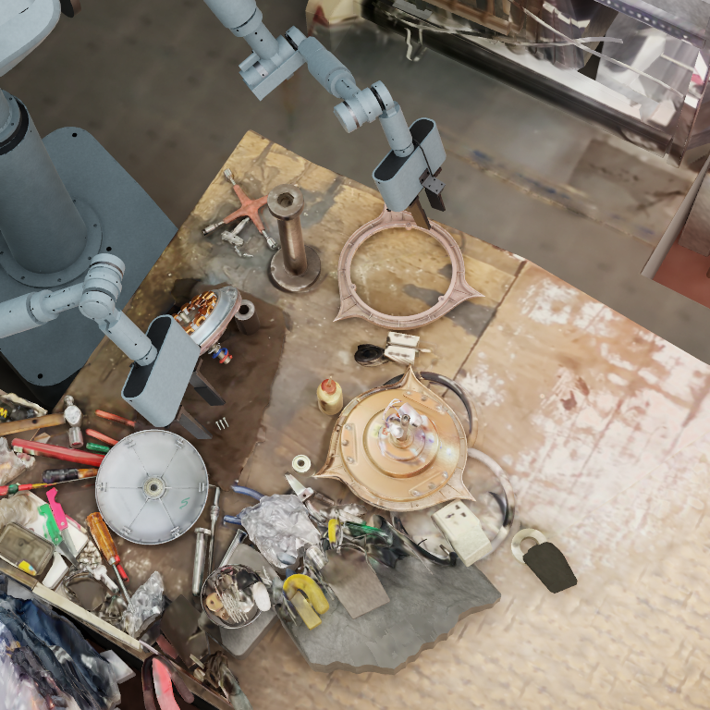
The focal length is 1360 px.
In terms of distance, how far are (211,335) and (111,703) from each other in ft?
2.120

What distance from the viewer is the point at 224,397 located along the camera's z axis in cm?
248.5

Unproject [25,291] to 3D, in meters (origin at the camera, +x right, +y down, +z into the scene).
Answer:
(-0.767, -0.147, 3.165)

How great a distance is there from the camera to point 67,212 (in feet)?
10.003

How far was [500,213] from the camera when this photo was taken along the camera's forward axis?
359.5 centimetres

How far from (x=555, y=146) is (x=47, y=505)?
1.863m

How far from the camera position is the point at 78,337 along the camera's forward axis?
3.114 metres

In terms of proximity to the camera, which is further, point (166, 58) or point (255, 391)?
point (166, 58)

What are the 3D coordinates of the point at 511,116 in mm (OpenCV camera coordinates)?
(428, -653, 3712)

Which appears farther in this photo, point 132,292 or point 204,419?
point 132,292

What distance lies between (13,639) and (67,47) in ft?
7.016

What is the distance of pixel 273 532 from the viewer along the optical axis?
2.326 m

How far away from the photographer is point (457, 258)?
2.571 metres

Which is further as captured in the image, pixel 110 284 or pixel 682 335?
pixel 682 335

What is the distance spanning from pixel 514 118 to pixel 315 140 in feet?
1.789

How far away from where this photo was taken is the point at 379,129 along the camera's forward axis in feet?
12.163

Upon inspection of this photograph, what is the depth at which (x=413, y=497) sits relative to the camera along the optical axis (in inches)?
92.31
